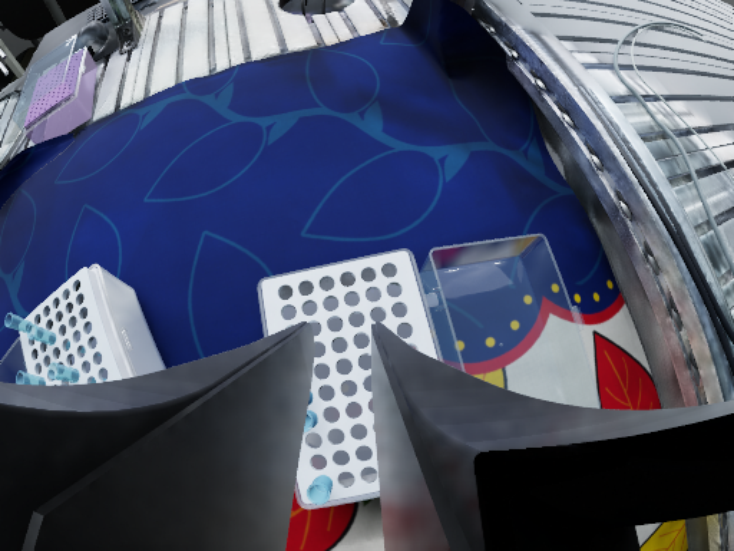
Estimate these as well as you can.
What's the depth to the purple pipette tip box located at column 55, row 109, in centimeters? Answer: The depth is 26.9 centimeters.
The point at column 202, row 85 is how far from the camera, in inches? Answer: The depth is 12.4 inches.
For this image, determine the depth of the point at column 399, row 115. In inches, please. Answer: Its depth is about 11.6 inches.
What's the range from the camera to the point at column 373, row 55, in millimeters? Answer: It's about 327 millimeters away.
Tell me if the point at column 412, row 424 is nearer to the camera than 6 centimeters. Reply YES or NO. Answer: YES
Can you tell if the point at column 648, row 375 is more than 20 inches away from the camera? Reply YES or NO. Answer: NO
